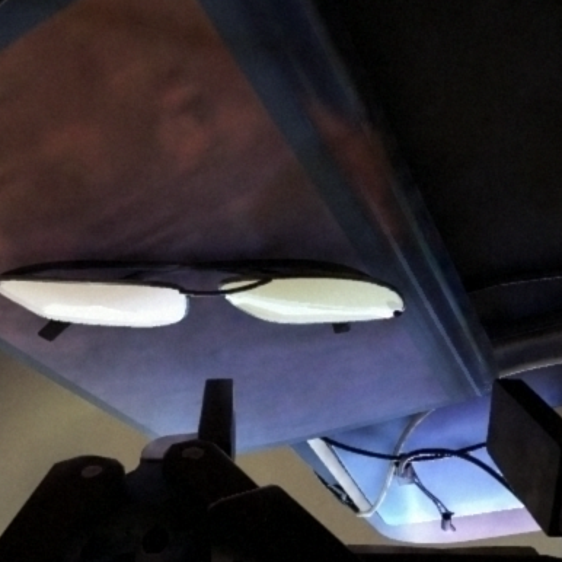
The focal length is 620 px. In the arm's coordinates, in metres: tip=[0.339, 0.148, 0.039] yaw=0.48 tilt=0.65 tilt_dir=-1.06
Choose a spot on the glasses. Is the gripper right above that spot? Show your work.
Glasses: at (88, 297)
Where the gripper would land: (340, 296)
Offset right in the image ≈ -0.077 m
Offset up in the image ≈ 0.001 m
Image right, in the arm's axes = (cos(yaw), sin(yaw)) = (cos(0.48), sin(0.48)) = (0.887, 0.462)
Image up, in the arm's axes = (-sin(yaw), cos(yaw)) = (-0.462, 0.887)
Move = offset right · image right + offset up · image up = -0.077 · (0.887, 0.462) + 0.001 · (-0.462, 0.887) = (-0.069, -0.035) m
Goal = tip + move = (0.339, 0.148) + (-0.069, -0.035) = (0.270, 0.113) m
Distance to move = √((-0.069)² + (-0.035)²) = 0.077 m
Lined up (within 0.02 m)? 0.077 ≥ 0.02, so no
